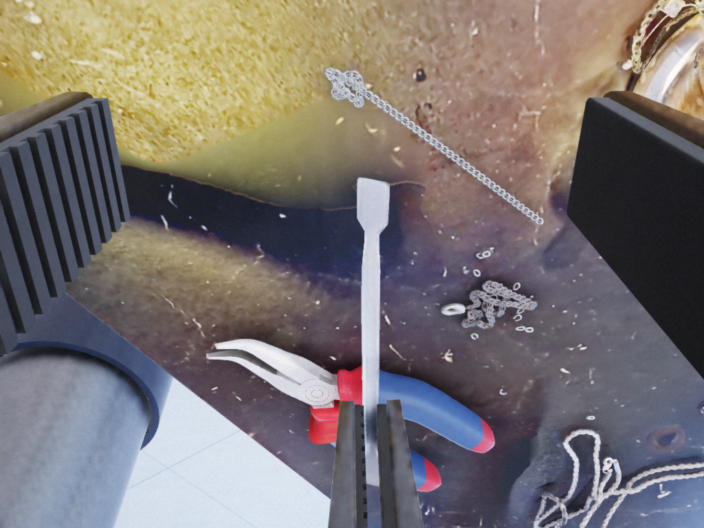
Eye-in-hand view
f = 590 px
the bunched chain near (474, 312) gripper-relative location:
right by 5.8 cm, then down by 11.9 cm, then forward by 12.9 cm
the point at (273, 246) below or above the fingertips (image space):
below
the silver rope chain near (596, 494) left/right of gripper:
right
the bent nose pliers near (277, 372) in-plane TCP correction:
left by 3.6 cm, then down by 14.6 cm
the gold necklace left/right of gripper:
right
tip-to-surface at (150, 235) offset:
left by 8.7 cm, then down by 7.6 cm, then forward by 12.3 cm
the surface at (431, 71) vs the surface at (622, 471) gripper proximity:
the surface at (431, 71)
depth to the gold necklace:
20.1 cm
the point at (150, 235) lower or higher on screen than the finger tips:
lower
